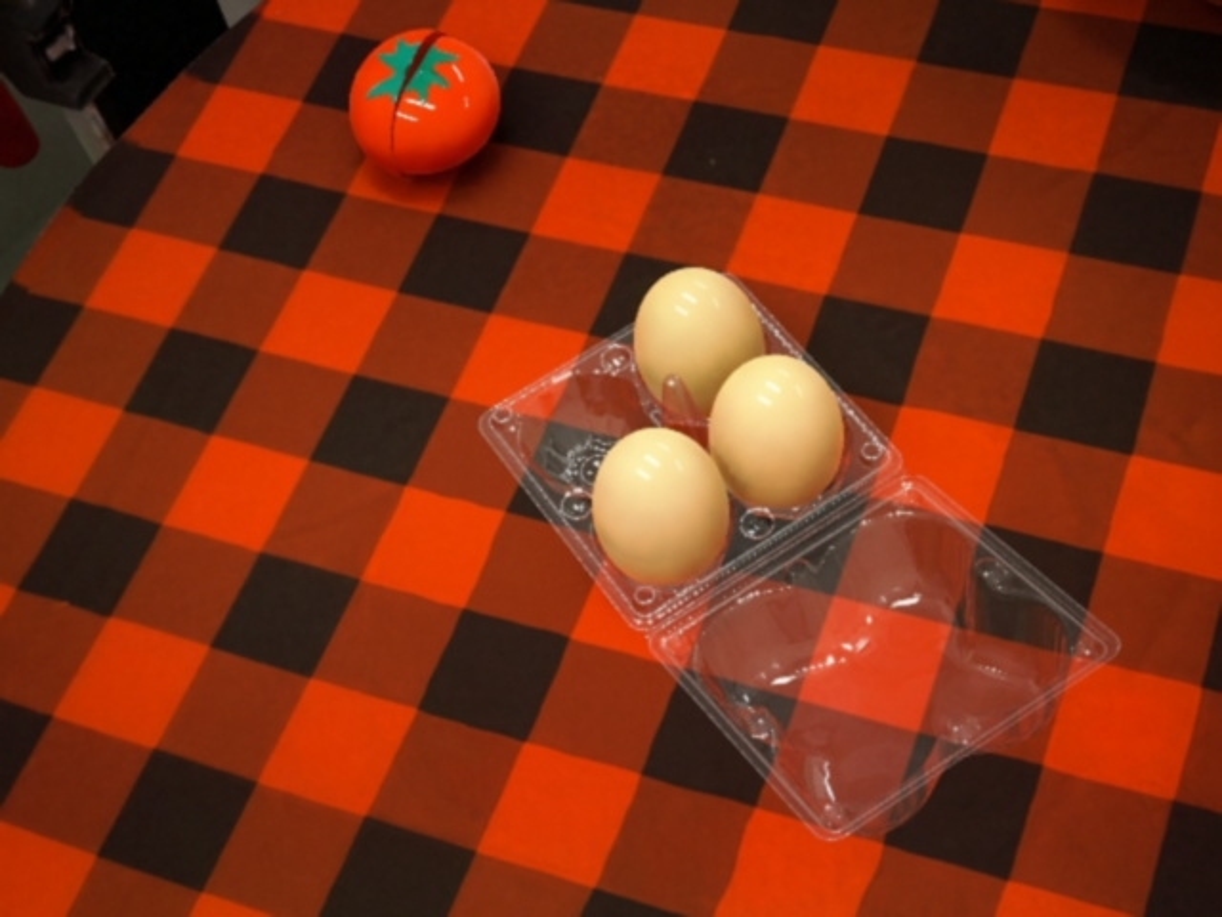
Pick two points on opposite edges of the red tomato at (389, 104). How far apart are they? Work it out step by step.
Physical span ≈ 5.2 cm
Edges: (375, 162), (407, 32)
Span in pixels = √((407 − 375)² + (162 − 32)²) = 134 px
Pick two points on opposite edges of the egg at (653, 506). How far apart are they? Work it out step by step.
Physical span ≈ 4.4 cm
Edges: (591, 506), (728, 506)
Span in pixels = 728 − 591 = 137 px
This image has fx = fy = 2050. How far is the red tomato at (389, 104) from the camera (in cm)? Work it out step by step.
Depth = focal length × physical span / span in pixels = 2050 × 5.2 / 134 = 79.6 cm
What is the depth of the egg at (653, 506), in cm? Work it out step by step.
Depth = focal length × physical span / span in pixels = 2050 × 4.4 / 137 = 65.8 cm
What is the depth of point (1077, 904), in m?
0.614
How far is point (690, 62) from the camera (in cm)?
83.0
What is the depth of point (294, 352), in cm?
77.6
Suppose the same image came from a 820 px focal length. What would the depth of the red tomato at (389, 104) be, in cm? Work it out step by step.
Depth = focal length × physical span / span in pixels = 820 × 5.2 / 134 = 31.8 cm
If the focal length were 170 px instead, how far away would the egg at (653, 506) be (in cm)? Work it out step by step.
Depth = focal length × physical span / span in pixels = 170 × 4.4 / 137 = 5.5 cm
